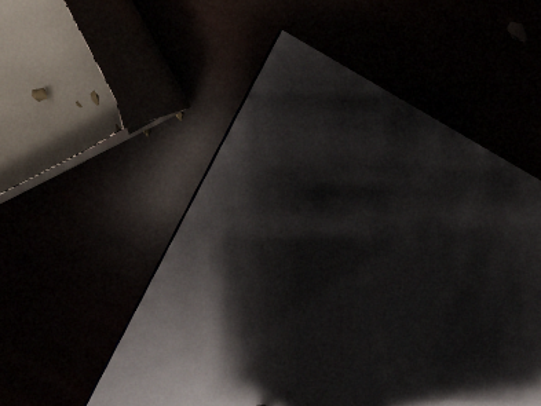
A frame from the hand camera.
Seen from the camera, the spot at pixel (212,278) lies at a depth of 0.171 metres.
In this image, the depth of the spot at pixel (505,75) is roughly 0.151 metres.
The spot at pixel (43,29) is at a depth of 0.154 metres.
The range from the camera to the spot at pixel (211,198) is 0.163 metres.
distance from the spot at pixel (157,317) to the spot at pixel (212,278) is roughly 0.023 metres
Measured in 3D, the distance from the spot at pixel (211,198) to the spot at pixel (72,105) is 0.047 metres.
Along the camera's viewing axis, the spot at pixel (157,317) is 0.176 metres out.
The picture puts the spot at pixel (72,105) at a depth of 0.159 metres.
